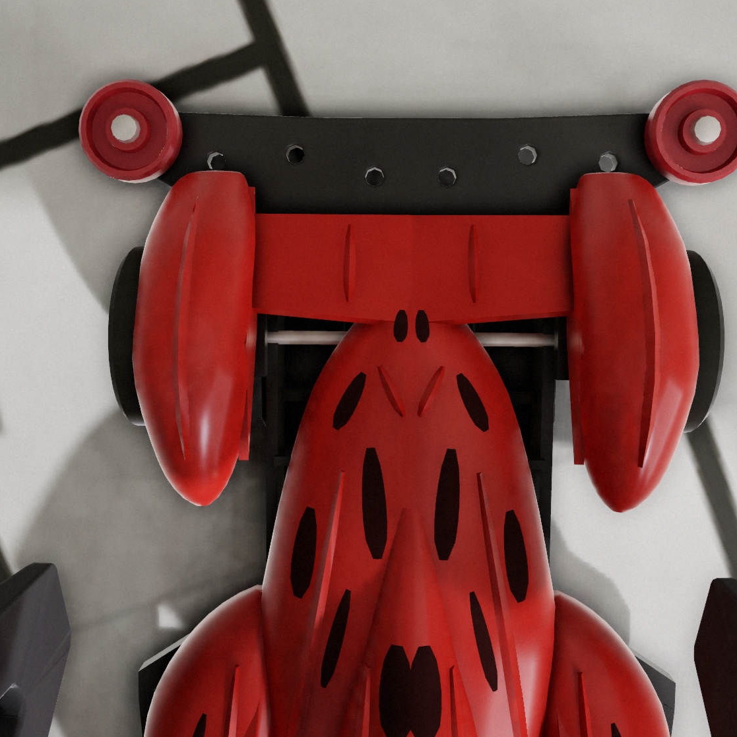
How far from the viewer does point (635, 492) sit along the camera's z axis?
104mm

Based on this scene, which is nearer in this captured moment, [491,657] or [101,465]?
[491,657]

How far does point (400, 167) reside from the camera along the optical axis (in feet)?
0.381

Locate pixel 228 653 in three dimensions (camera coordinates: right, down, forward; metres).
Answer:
(-0.018, 0.037, 0.111)

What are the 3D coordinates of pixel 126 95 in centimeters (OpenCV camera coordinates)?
(-3.2, -3.7, 11.2)

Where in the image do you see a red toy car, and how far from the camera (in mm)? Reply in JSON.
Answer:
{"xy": [394, 474], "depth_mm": 105}

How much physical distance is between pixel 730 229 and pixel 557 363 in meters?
0.036

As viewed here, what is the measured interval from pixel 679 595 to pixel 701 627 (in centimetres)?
1.9

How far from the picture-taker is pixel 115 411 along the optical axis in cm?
12.7

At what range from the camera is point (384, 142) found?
0.116m

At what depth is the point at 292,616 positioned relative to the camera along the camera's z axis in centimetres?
10.7

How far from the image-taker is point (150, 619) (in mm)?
131

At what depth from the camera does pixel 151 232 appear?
10.6 centimetres

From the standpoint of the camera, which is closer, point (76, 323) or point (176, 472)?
point (176, 472)

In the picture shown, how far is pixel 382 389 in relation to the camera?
4.19 inches

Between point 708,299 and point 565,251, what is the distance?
18 millimetres
